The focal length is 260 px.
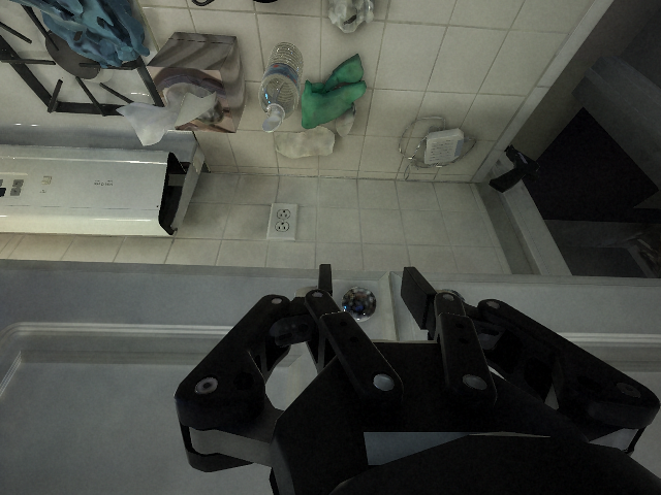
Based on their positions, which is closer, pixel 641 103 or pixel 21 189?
pixel 21 189

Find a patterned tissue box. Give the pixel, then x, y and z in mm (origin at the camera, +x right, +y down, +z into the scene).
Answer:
(210, 72), at (-186, -270, 407)

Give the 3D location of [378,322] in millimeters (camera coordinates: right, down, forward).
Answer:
(41, 64, 227)

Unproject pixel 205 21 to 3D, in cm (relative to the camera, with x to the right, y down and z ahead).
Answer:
(-21.7, -39.2, 45.7)

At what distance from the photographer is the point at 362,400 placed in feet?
0.233

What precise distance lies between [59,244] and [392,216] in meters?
0.783

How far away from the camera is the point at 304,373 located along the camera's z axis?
0.205 m

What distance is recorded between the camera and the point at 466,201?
73.5 centimetres

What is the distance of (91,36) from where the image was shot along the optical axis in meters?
0.428

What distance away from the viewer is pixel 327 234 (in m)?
0.649

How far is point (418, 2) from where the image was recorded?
1.431 feet

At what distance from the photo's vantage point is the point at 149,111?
39.1 cm

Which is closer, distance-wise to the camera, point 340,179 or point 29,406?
point 29,406

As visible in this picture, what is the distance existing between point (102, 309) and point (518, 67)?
0.751m

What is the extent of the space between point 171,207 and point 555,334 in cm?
70.6

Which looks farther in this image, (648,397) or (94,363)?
(94,363)

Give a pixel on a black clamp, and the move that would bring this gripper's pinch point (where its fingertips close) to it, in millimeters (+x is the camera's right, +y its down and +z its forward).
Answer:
[503,184], offset (396, -173, 467)

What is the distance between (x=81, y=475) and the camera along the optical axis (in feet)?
0.536

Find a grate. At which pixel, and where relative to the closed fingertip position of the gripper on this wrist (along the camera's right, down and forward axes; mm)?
(25,72), offset (-641, -374, 362)

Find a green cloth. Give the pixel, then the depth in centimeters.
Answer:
(319, 105), 53.9 centimeters

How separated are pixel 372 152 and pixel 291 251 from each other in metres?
0.330

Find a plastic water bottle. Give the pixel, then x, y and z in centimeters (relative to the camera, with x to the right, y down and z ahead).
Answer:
(278, 95), at (-7.9, -23.0, 39.8)
